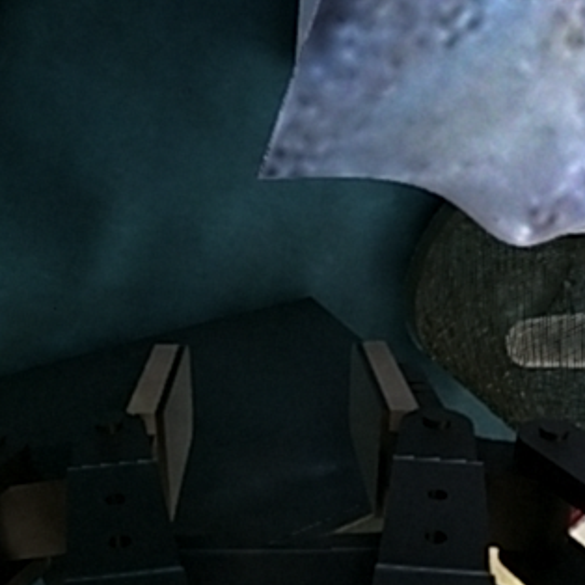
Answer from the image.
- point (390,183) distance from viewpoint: 0.230 m
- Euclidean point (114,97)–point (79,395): 0.078 m
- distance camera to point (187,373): 0.153 m
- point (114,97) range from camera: 0.174 m
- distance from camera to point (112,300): 0.201 m
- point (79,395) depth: 0.187 m
